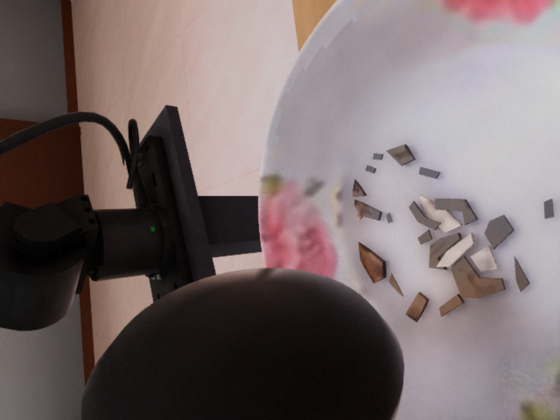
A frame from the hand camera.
The range from the camera to pixel [464, 296] is one hundred sixty-eight millimetres.
Pixel [405, 3] and pixel [430, 286] are one hundred twenty-three millimetres apart.
The direct distance between pixel [464, 296] and pixel [351, 94] works out to one hundred seven millimetres.
Pixel [309, 222] and pixel [465, 362] are ninety-nine millimetres apart.
The range from the camera to pixel [405, 3] is one hundred sixty-five millimetres.
Relative to pixel [465, 362], pixel [300, 103] is further back by forty-four millimetres.
With pixel [430, 286] set to zero depth, pixel [309, 222] sits at thirty-seven millimetres.
